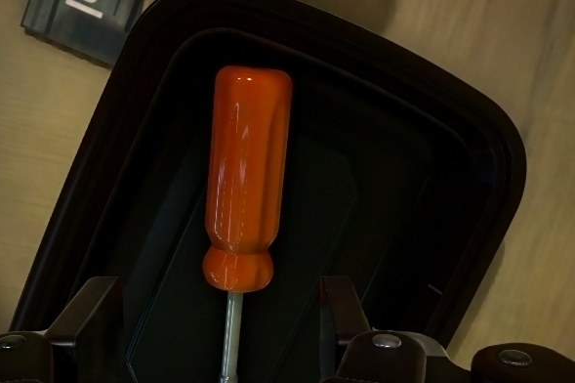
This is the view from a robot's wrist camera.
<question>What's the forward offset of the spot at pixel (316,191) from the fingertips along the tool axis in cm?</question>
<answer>12.1 centimeters</answer>
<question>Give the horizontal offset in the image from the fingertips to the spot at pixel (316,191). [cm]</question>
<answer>right by 3.2 centimeters</answer>
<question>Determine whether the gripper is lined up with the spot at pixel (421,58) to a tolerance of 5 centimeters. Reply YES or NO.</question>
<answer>NO</answer>
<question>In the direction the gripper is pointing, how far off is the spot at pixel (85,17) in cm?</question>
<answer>15.1 centimeters</answer>
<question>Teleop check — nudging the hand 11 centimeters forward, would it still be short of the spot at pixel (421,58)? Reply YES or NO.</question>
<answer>NO</answer>
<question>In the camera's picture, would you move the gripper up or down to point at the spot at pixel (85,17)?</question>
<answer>up</answer>
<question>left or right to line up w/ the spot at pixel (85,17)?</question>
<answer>left</answer>
